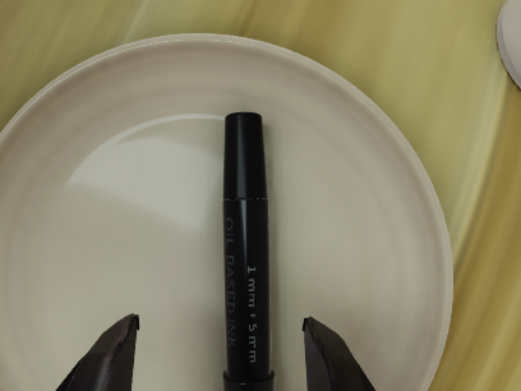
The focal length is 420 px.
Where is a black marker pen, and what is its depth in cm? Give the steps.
Position in the image: (253, 234)
Edges: (225, 290), (270, 289)
Apparent size = √((270 - 225)² + (290 - 289)²) = 45 px
True size ≈ 1.6 cm
Depth = focal length · true size / apparent size = 420 · 1.6 / 45 = 14.9 cm
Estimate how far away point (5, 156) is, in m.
0.149
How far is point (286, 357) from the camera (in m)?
0.155
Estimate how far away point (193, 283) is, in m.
0.158
